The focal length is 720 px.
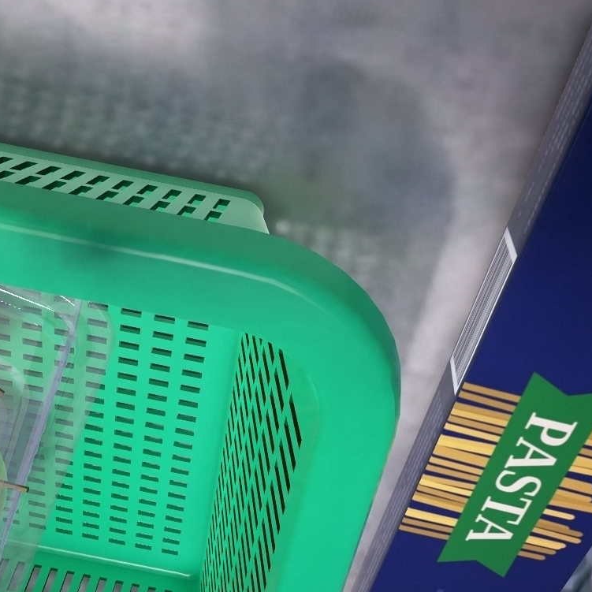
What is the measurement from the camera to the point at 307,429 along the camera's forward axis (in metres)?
0.150

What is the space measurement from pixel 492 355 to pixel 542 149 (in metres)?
0.062

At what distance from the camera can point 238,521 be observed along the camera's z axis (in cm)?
22.4

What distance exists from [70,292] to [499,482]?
172mm

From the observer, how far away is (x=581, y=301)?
0.674 feet

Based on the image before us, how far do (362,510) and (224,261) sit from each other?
0.064 meters

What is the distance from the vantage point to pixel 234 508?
23.5cm

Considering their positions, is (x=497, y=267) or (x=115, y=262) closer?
(x=115, y=262)

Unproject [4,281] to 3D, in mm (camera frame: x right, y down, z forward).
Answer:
(-53, -3, 129)

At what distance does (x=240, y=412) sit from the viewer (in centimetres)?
23.1

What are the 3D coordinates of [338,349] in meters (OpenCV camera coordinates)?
(0.008, 0.010, 0.129)

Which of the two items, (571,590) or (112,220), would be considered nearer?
(112,220)

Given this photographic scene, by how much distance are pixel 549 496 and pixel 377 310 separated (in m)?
0.147

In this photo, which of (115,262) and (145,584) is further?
(145,584)

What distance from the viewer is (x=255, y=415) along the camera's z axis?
0.674 feet

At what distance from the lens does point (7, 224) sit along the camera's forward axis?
4.85 inches

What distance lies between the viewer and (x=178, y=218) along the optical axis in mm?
129
